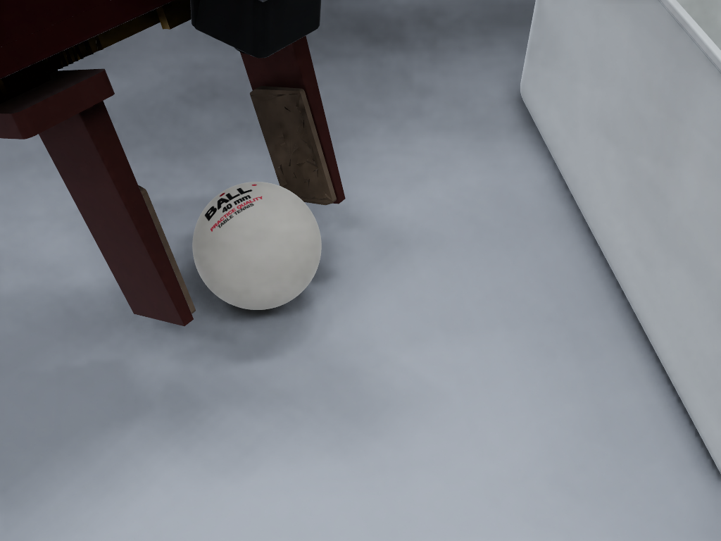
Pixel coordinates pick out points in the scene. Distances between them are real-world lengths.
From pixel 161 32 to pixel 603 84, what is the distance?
0.207 metres

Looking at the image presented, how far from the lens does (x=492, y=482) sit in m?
0.239

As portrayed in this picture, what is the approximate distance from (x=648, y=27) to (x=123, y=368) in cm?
19.2

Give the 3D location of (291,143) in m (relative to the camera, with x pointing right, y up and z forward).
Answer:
(-0.022, 0.041, 0.276)

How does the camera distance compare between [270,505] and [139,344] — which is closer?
[270,505]

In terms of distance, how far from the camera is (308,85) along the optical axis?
263mm

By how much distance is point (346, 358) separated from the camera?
0.266 metres

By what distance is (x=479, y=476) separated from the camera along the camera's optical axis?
240 millimetres

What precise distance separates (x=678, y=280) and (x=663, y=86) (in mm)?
59

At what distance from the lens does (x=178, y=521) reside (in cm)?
22.1

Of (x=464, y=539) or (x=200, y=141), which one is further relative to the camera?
(x=200, y=141)

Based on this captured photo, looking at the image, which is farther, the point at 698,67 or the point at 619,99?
the point at 619,99

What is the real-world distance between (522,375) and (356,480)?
0.066m

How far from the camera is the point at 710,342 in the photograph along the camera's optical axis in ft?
0.802

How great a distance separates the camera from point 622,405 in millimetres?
264

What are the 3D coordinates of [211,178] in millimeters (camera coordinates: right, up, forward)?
(-56, 35, 324)

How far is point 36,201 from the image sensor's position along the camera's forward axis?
305 mm

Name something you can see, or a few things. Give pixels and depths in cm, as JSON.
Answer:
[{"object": "white ping pong ball", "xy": [250, 241], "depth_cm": 24.9}]
